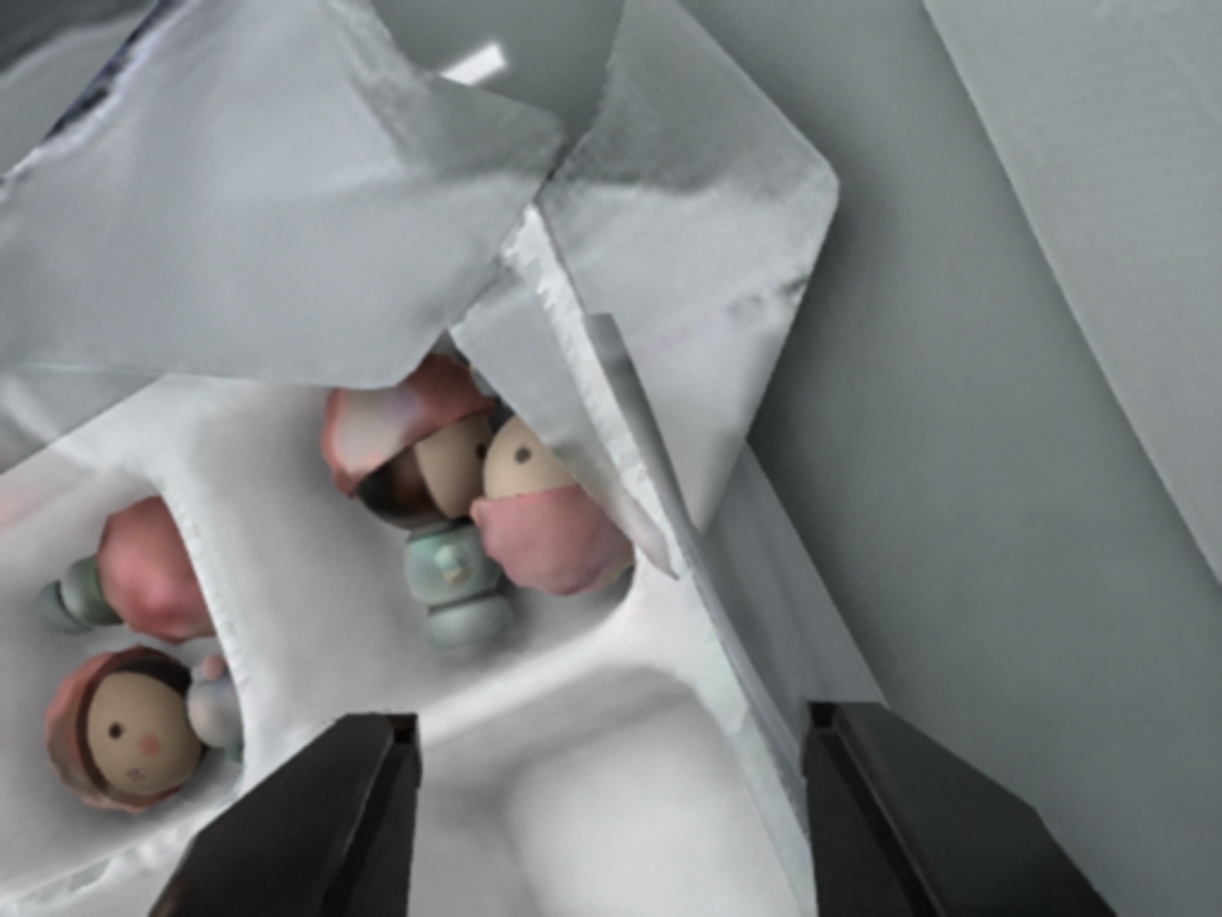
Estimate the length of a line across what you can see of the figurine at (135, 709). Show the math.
Physical size: about 1.9 cm
Endpoints: (109, 652), (174, 792)
Apparent size = sqrt((174 - 109)^2 + (792 - 652)^2) = 154 px
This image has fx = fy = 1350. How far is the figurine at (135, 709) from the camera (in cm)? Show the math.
Distance from the camera = focal length * physical size / apparent size = 1350 * 1.9 / 154 = 16.7 cm
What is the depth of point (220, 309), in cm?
13.1
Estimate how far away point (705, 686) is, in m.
0.117
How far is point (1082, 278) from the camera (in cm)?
13.1
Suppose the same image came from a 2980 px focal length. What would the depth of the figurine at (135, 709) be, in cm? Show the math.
Distance from the camera = focal length * physical size / apparent size = 2980 * 1.9 / 154 = 36.8 cm
